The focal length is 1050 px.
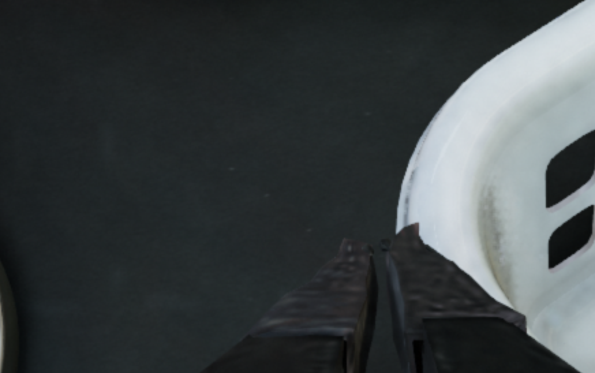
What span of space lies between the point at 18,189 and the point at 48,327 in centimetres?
4.7

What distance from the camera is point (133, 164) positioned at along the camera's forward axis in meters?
0.34

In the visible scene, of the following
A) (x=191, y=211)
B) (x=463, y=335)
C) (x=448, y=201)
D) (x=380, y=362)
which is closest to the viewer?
(x=463, y=335)

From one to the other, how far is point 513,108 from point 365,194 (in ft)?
0.40

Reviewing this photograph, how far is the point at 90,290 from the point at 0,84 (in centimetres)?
8.0

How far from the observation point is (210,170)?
1.082ft

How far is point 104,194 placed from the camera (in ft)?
1.09

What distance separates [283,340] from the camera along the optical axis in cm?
12.2

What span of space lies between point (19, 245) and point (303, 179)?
8.9cm

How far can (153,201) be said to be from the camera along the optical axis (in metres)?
0.33

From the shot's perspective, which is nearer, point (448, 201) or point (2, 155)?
point (448, 201)

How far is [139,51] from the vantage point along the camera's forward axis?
1.147ft

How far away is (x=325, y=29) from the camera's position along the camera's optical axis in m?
0.34

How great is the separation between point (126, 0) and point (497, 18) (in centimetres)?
12.5

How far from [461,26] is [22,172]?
0.15 metres

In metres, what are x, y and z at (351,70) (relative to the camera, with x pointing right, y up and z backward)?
(0.017, 0.037, -0.335)

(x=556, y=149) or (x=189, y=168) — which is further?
(x=189, y=168)

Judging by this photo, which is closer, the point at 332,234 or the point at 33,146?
the point at 332,234

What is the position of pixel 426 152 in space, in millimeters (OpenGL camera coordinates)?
(25, 6, -199)

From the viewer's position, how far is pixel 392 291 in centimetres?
14.5

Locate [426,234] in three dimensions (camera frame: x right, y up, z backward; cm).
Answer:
(2.4, -0.9, -19.2)

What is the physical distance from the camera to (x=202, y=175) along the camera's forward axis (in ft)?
1.08

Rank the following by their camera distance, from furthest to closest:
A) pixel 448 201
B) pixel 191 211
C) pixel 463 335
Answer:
pixel 191 211
pixel 448 201
pixel 463 335
